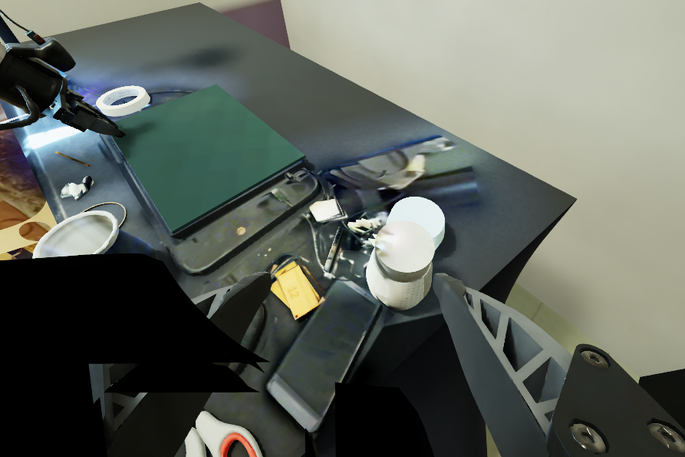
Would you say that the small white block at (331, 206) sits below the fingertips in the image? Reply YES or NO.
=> NO
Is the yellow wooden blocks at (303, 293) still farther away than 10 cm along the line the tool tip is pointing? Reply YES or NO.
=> YES
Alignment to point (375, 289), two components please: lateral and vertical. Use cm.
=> 2.1 cm right, then 12.1 cm down
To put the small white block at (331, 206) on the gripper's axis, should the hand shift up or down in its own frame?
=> Down
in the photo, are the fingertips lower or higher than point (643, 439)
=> Higher
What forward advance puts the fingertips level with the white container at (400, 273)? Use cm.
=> 13.7 cm
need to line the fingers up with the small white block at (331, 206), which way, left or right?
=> Left
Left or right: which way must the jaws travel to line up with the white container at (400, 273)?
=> Right
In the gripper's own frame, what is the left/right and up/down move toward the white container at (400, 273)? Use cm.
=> 4.6 cm right, then 7.8 cm down
